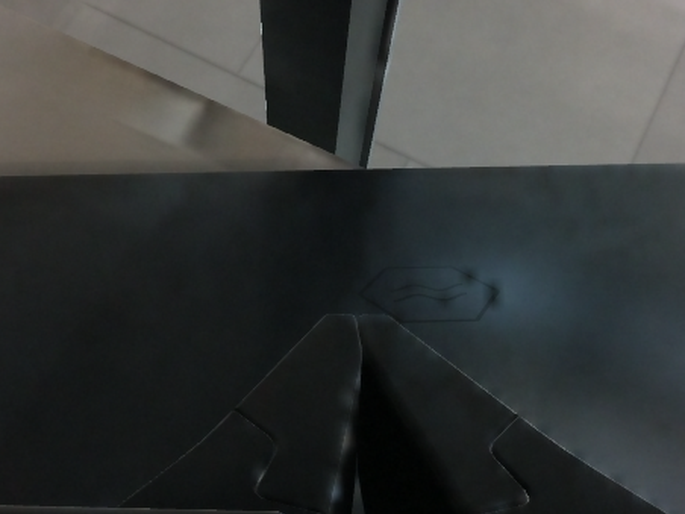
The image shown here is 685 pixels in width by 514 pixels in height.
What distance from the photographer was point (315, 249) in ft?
0.865

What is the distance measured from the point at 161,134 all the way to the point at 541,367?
0.232 metres

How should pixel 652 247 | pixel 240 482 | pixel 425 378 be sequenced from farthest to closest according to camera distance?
1. pixel 652 247
2. pixel 425 378
3. pixel 240 482

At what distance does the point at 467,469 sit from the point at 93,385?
141mm

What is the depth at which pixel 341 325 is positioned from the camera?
0.101m

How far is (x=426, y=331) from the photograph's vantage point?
0.214 m

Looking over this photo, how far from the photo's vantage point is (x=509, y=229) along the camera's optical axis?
281mm

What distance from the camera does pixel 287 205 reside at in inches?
11.89

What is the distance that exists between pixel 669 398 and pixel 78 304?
15.5 centimetres

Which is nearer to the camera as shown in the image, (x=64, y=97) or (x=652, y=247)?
(x=652, y=247)

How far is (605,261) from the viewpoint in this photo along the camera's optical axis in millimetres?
257

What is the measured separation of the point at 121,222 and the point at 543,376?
16.1 centimetres

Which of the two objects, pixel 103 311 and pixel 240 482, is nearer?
pixel 240 482

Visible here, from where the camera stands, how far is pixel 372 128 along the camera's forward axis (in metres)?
0.564

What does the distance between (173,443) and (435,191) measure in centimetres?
17.8

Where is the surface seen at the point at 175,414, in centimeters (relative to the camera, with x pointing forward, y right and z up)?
(17.7, -3.7, -3.5)

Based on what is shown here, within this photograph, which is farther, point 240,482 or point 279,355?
point 279,355

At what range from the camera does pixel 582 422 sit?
17.7 cm

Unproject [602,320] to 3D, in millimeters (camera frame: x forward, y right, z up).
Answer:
(220, 70, -17)

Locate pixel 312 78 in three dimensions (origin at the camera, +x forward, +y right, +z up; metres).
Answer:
(0.439, -0.016, 0.097)

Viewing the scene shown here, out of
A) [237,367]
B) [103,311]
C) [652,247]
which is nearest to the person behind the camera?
[237,367]

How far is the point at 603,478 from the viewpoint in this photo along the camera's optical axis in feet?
0.210
